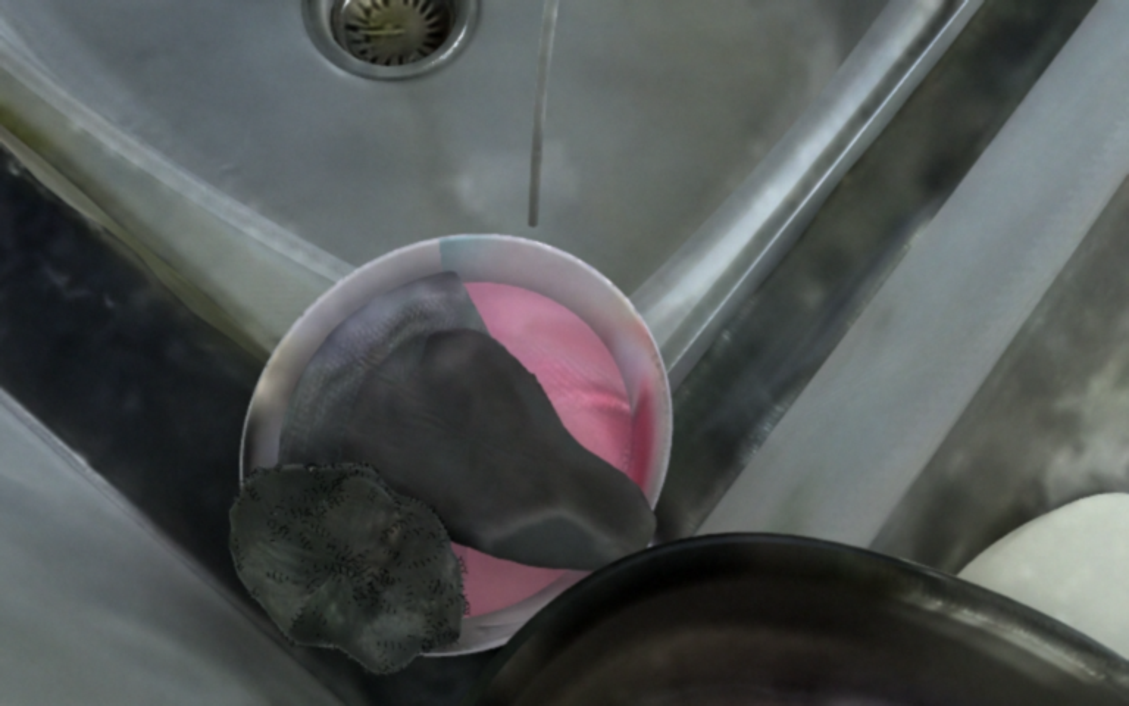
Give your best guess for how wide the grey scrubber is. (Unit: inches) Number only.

2.2

